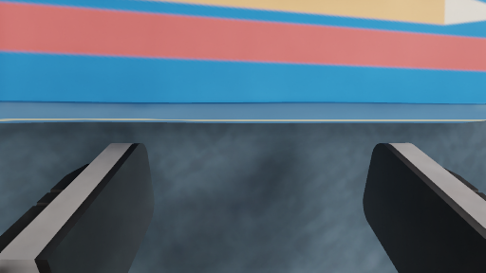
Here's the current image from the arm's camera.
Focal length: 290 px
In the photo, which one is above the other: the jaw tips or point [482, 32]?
point [482, 32]

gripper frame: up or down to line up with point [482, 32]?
up

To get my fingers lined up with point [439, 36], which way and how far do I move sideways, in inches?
right by 1.5 in

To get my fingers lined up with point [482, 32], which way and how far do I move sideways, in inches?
right by 2.0 in

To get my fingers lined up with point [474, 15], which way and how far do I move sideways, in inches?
right by 1.9 in

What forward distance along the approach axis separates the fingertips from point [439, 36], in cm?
about 0.5 cm

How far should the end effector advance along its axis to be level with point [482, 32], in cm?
about 0.9 cm

